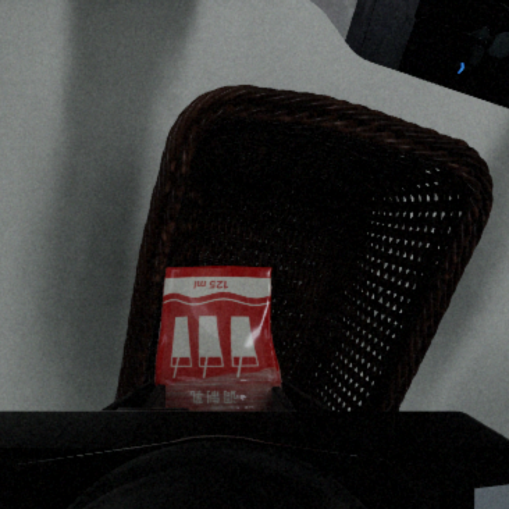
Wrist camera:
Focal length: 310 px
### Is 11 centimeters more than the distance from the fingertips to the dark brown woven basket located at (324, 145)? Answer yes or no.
No.

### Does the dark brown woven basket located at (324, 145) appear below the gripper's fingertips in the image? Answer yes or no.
No.

